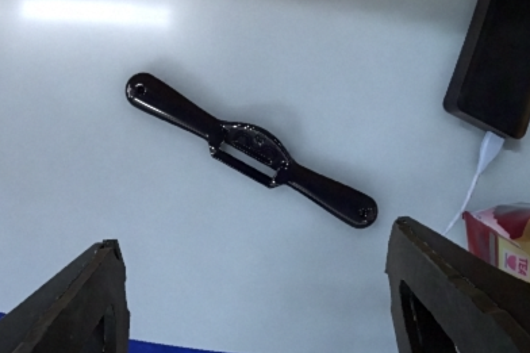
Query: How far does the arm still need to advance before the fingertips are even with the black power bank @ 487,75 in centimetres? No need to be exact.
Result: 22 centimeters
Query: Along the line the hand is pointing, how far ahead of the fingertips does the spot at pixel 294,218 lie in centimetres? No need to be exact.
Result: 20 centimeters
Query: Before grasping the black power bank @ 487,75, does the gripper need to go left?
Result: nope
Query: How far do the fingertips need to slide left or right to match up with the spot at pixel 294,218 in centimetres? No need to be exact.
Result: right 3 centimeters
